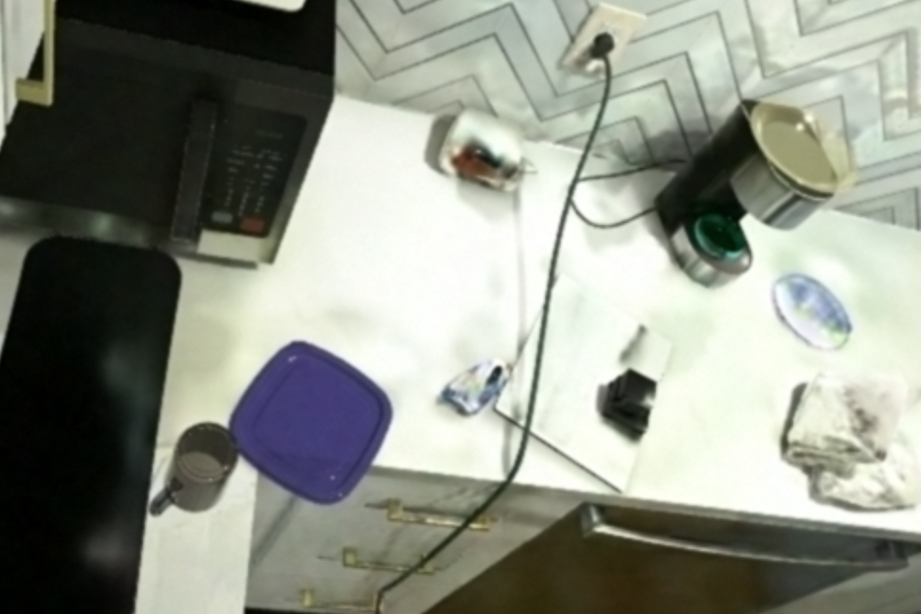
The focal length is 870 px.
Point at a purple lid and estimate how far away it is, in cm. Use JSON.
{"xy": [288, 409], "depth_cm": 106.9}
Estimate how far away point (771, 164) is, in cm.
126.2
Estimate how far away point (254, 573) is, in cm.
149.3
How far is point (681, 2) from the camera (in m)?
1.286
